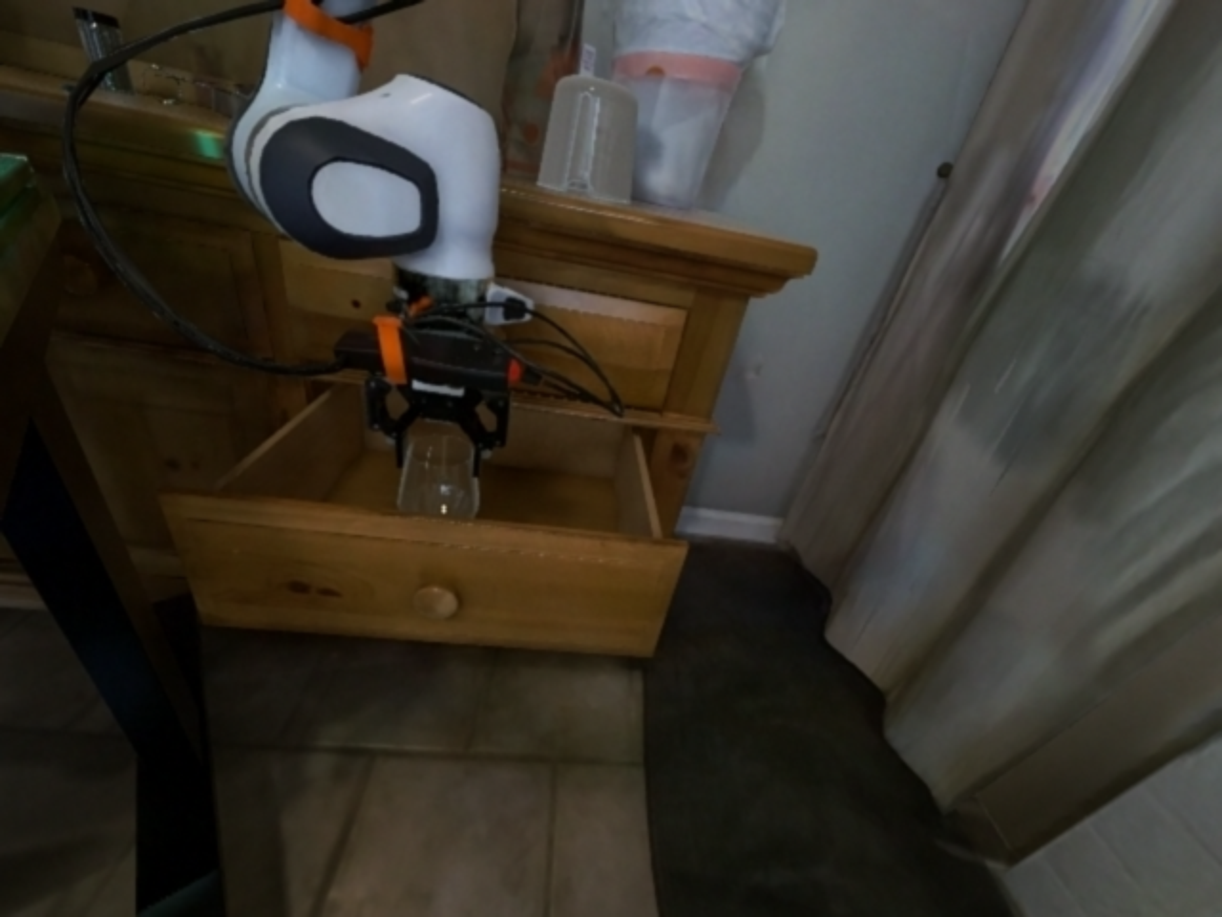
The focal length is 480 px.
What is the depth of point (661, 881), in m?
0.728
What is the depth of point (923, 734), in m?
0.903
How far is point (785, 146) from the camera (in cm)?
96.2
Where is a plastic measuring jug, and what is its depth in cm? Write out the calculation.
Position in the image: (579, 161)
Endpoints: (548, 129), (635, 145)
Span in the image = sqrt((635 - 548)^2 + (145 - 129)^2) = 88 px
Real span ≈ 11.2 cm
Distance from the camera = focal length * real span / span in the image = 480 * 11.2 / 88 = 61.1 cm
